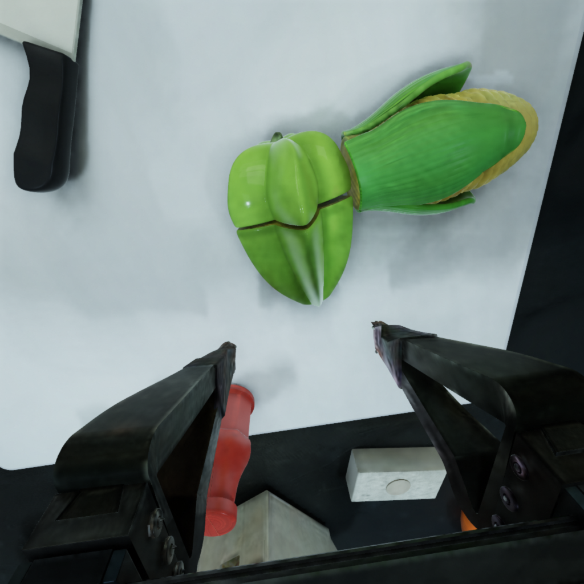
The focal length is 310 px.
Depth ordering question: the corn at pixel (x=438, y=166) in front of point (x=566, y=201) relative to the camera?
Yes.
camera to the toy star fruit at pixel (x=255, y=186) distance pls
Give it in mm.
Looks like 115 mm.
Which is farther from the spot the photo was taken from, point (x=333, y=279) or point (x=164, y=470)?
Farther: point (x=333, y=279)
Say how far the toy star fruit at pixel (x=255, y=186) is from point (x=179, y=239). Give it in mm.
It comes to 61 mm.
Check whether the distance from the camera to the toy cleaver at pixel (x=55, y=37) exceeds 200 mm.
No.
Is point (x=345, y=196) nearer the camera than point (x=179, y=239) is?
Yes.
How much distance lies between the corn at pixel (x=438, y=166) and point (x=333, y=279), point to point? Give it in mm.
approx 64 mm
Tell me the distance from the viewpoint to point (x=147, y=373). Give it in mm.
Estimated at 193 mm.
